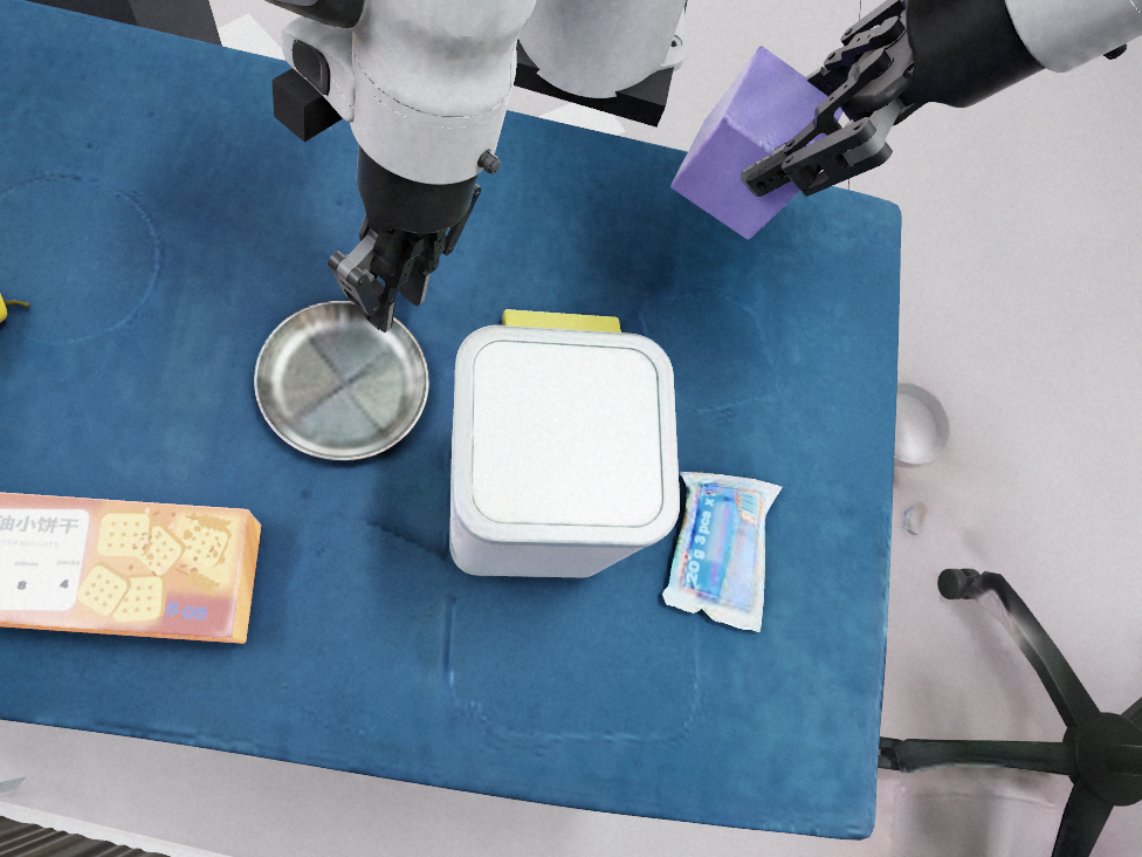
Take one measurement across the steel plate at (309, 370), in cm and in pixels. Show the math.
Real span ≈ 14.1 cm
Opposite edges: (259, 351), (422, 413)
Span in pixels = √((422 − 259)² + (413 − 351)²) = 174 px
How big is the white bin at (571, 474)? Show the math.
Real span ≈ 14.0 cm
Opposite edges: (451, 449), (677, 454)
Span in pixels = √((677 − 451)² + (454 − 449)²) = 226 px
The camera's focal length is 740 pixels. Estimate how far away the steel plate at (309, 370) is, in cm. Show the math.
Distance = focal length × real span / span in pixels = 740 × 14.1 / 174 = 60.0 cm
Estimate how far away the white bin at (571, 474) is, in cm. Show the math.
Distance = focal length × real span / span in pixels = 740 × 14.0 / 226 = 45.8 cm
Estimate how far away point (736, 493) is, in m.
0.624
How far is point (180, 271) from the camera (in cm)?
62.2
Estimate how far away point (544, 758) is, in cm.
57.3
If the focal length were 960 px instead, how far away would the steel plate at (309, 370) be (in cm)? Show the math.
Distance = focal length × real span / span in pixels = 960 × 14.1 / 174 = 77.8 cm
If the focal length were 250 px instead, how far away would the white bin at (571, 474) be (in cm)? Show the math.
Distance = focal length × real span / span in pixels = 250 × 14.0 / 226 = 15.5 cm
